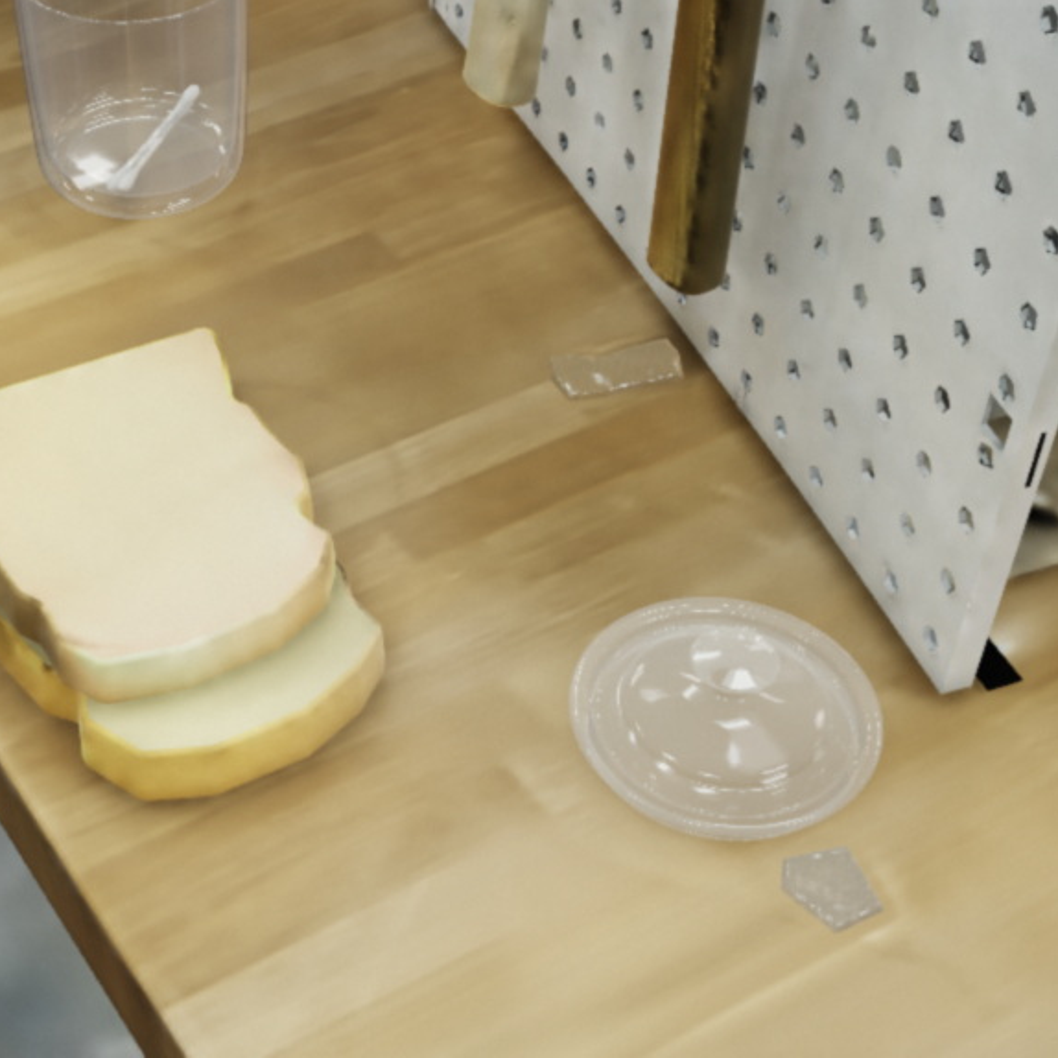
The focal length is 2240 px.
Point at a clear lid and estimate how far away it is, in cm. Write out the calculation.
Location: (728, 697)
Endpoints: (570, 718), (882, 718)
Apparent size = 882 - 570 = 312 px
True size: about 9.3 cm
Depth = focal length * true size / apparent size = 2240 * 9.3 / 312 = 66.8 cm
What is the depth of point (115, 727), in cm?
66.0
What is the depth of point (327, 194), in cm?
88.3
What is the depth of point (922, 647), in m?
0.69
